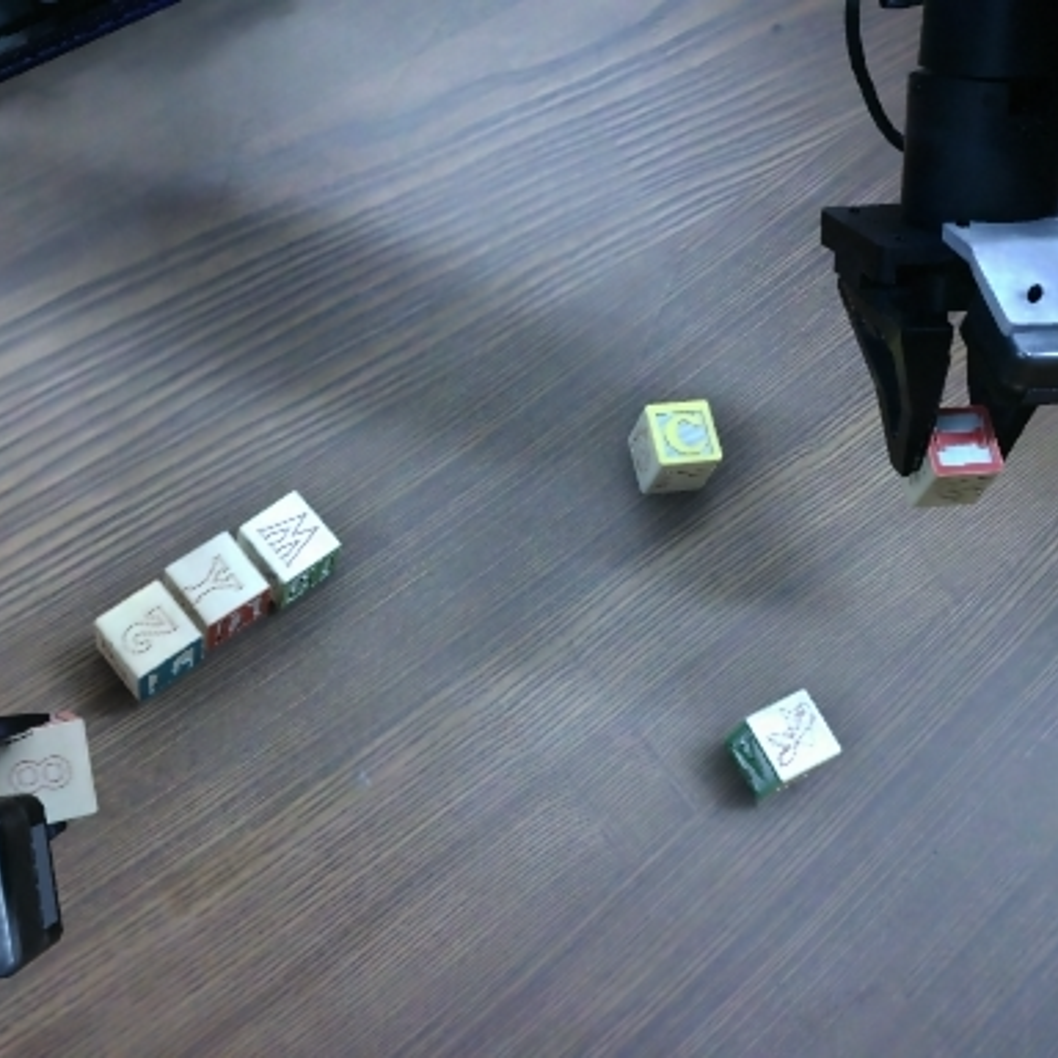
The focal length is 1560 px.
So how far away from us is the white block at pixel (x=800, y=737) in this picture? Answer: Somewhere near 63.2 cm.
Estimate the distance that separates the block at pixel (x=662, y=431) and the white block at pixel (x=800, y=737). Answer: That's roughly 14.5 cm.
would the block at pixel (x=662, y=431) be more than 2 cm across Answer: Yes
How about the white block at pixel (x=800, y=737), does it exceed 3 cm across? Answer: Yes
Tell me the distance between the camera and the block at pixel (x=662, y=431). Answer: Around 68.1 cm.
